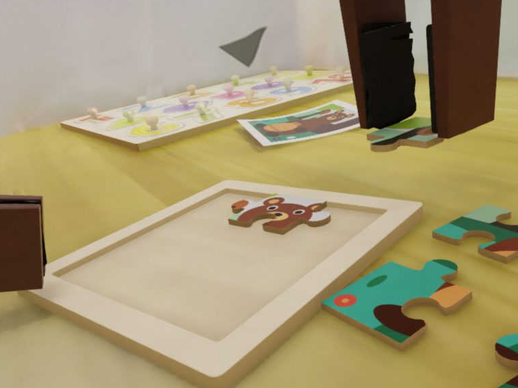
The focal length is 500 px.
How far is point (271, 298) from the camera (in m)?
0.15
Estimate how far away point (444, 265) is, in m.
0.15
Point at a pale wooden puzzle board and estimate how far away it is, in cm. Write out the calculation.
Position in the image: (211, 270)
Endpoints: (109, 340), (405, 200)
Size in pixels = √((405 - 109)² + (340 - 200)²) = 327 px
Real size ≈ 11.3 cm
Depth = focal length × real size / size in pixels = 500 × 11.3 / 327 = 17.3 cm
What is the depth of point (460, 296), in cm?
13.3
